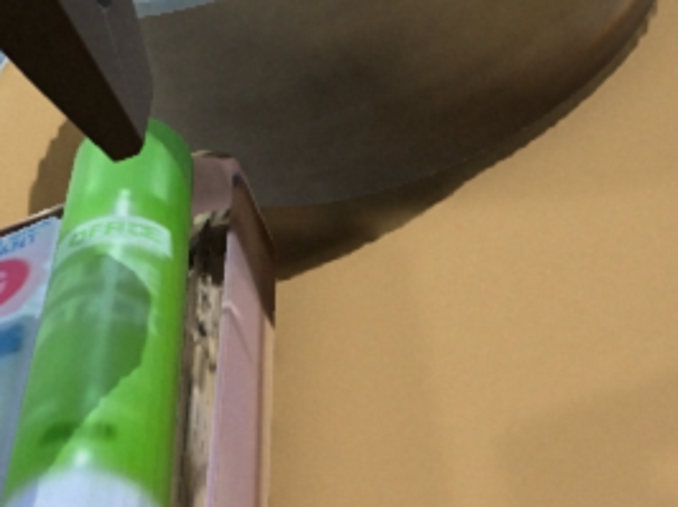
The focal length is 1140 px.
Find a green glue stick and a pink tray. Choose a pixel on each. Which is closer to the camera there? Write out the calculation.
Green glue stick: pixel (103, 301), depth: about 14.2 cm
Pink tray: pixel (251, 268), depth: about 17.1 cm
Compare the depths: 14.2 < 17.1
Closer: green glue stick
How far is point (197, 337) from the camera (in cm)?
16.3
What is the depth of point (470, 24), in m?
0.170
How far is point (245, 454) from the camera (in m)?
0.146
